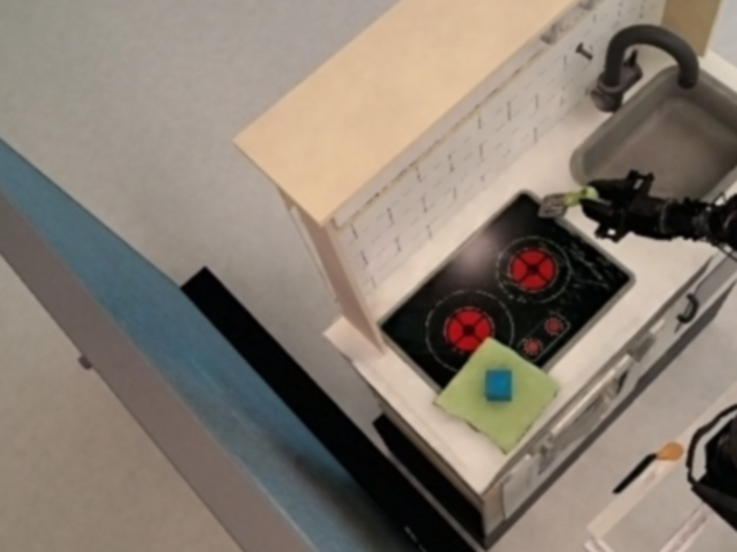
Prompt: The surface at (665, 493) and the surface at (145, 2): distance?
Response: about 1.74 m

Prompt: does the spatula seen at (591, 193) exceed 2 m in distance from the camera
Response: nope

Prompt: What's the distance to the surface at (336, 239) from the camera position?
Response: about 0.78 m

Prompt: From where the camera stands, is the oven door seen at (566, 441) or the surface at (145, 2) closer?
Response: the oven door seen at (566, 441)

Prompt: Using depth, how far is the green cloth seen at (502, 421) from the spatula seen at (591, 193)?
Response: about 0.29 m

